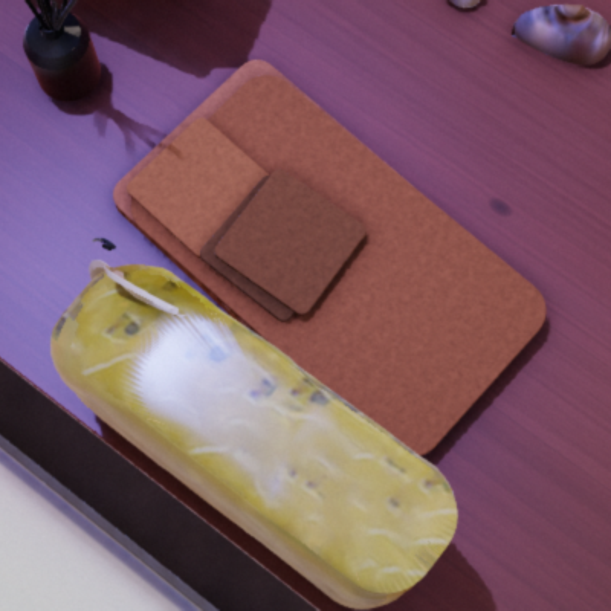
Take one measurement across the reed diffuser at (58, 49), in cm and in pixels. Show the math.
Actual span ~ 6.2 cm
Edges: (29, 60), (90, 38)
Span in the image = sqrt((90 - 29)**2 + (60 - 38)**2) = 65 px
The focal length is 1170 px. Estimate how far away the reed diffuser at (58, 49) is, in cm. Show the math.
Distance from the camera = focal length * actual span / span in the image = 1170 * 6.2 / 65 = 111.6 cm
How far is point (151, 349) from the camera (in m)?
0.87
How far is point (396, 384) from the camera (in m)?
1.05
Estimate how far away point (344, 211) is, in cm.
110.5
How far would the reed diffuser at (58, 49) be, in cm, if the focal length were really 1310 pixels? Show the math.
Distance from the camera = focal length * actual span / span in the image = 1310 * 6.2 / 65 = 125.0 cm
